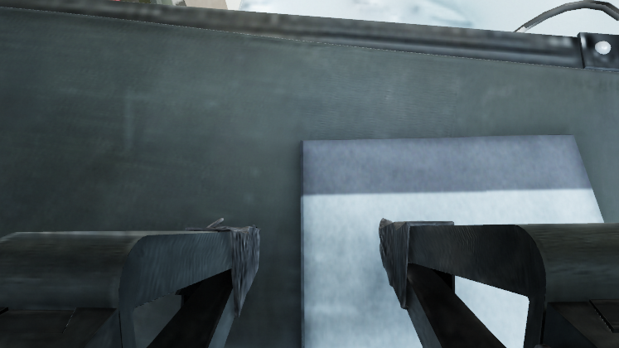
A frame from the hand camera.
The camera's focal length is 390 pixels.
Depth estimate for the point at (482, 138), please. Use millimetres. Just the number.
155
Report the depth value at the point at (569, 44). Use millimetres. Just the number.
178
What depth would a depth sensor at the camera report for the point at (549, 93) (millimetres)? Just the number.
168
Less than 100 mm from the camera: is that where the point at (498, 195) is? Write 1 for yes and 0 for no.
0
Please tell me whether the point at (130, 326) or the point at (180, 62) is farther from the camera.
point at (180, 62)
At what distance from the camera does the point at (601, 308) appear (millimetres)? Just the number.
47
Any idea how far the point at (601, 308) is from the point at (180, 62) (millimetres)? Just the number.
174
